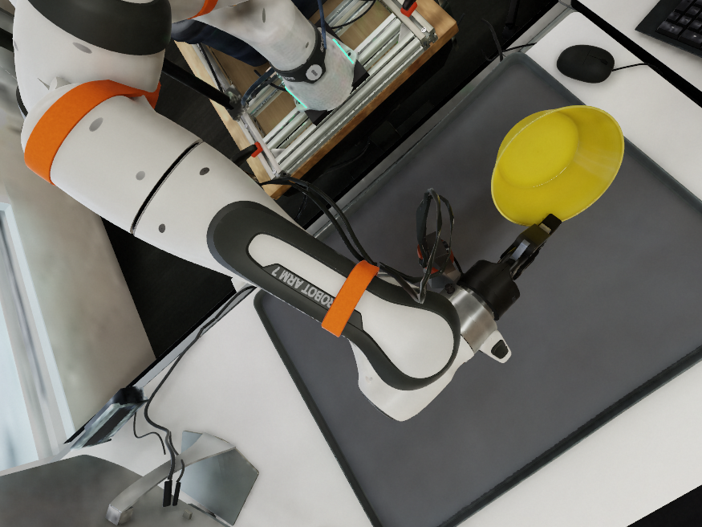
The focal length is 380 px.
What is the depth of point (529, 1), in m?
1.58
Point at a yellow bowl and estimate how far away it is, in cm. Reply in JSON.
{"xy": [528, 186], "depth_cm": 58.3}
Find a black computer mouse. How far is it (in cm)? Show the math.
Location: (586, 69)
Edge pixels: (559, 55), (612, 70)
Span in the image = √((612 - 559)² + (70 - 55)²) = 55 px
Actual span ≈ 9.9 cm
Distance = focal length · actual span / span in the image = 380 · 9.9 / 55 = 68.4 cm
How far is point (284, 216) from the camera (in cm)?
34.0
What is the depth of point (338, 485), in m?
0.78
